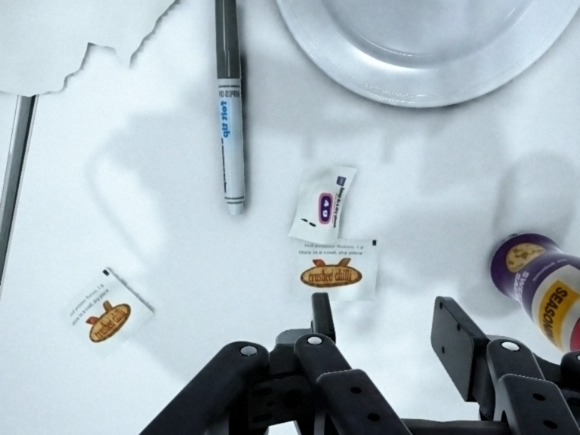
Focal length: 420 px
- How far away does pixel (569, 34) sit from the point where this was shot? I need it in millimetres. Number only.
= 254
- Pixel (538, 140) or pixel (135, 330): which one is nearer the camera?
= pixel (538, 140)
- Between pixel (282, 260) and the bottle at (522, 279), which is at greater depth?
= pixel (282, 260)
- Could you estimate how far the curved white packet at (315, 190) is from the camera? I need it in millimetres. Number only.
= 277
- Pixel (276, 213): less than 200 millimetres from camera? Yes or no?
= No.
